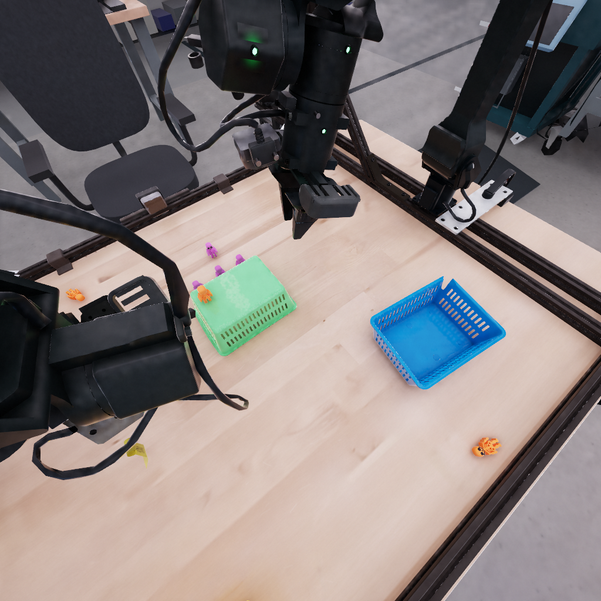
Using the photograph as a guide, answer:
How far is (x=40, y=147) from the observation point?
40.44 inches

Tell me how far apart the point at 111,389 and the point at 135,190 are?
1.38 m

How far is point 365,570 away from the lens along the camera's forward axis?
0.948ft

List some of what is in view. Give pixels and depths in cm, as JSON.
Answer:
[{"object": "blue basket", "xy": [428, 357], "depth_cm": 40.0}, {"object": "green basket", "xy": [237, 289], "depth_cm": 41.2}]

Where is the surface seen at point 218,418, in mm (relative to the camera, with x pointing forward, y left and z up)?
(374, 119, -169)

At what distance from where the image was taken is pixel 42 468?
185 millimetres

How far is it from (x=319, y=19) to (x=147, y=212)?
0.51 metres

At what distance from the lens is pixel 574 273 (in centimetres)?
46.5

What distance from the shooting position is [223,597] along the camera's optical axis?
28.4 cm

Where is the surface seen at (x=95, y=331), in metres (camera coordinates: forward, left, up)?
(0.130, 0.103, -0.015)

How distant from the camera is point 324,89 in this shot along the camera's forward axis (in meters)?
0.23

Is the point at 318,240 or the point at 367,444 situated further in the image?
the point at 318,240

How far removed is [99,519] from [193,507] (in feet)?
0.39

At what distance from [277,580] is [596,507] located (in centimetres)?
134.2

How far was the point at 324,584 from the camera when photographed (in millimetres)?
285

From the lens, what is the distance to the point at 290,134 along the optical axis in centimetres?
26.5

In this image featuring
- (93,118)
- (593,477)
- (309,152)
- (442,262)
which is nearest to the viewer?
(309,152)
